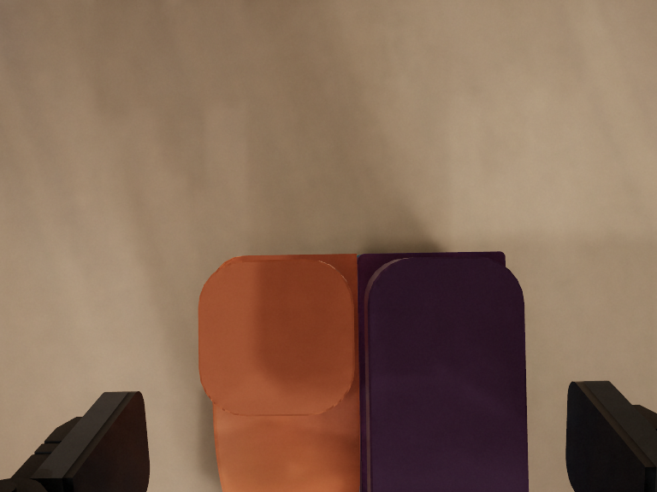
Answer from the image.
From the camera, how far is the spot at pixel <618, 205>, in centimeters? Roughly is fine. Somewhere near 23 cm.
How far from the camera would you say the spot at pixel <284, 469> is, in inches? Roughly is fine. Somewhere near 6 in.
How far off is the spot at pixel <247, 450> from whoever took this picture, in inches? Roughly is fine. Estimated at 6 in.
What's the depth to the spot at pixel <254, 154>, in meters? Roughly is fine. 0.23 m from the camera.
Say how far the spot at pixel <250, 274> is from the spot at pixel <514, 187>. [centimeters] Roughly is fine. Just about 12 cm.
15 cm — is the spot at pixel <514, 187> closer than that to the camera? No.
